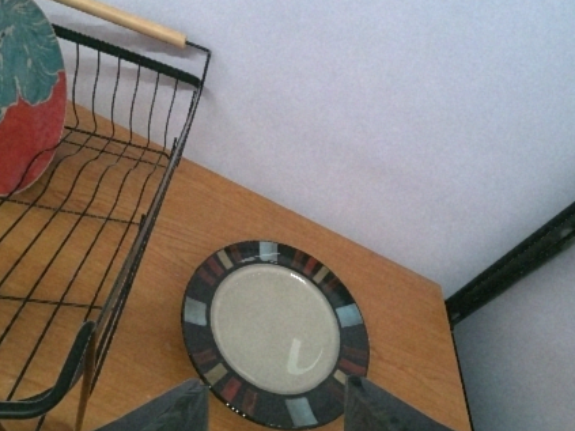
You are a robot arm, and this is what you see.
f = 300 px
up-down alignment to point (302, 415), tool frame: down by 156 mm
distance, fingertips to point (264, 333): 280 mm
forward reach from fingertips to the beige plate at (256, 316): 270 mm
point (302, 415) approach depth from the jaw tips: 189 mm
lateral move to align with the beige plate at (256, 316): left by 26 mm
point (408, 324) L/R of the gripper: right
